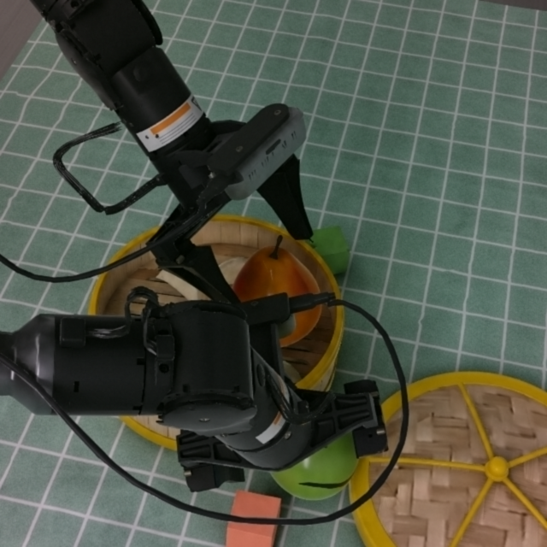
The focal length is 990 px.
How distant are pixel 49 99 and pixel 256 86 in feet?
0.770

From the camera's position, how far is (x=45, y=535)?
77.4 centimetres

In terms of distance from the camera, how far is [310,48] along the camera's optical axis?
118.3cm

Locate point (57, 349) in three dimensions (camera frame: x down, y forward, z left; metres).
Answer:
(0.041, 0.527, 0.115)

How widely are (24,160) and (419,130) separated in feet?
1.414

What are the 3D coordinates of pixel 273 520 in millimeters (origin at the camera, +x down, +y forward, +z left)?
(131, 526, 0)

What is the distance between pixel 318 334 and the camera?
875 millimetres

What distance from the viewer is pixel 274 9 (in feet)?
4.050

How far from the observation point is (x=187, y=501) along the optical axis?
79.4cm

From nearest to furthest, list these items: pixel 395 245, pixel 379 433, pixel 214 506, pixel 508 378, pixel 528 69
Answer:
pixel 379 433
pixel 214 506
pixel 508 378
pixel 395 245
pixel 528 69

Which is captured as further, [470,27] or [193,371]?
[470,27]

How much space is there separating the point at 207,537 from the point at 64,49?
15.32 inches

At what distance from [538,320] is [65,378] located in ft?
1.766

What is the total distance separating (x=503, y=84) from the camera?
1.151 meters

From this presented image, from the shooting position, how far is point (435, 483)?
781mm

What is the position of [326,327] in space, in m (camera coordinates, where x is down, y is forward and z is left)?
(0.048, 0.880, -0.048)

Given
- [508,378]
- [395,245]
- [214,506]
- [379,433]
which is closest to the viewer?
[379,433]

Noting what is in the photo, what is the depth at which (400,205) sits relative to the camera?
1.018 m

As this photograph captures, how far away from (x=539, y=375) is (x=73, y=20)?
19.79 inches

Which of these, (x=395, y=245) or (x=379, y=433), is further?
(x=395, y=245)

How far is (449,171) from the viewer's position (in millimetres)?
1054

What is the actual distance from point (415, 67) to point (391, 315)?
376 mm
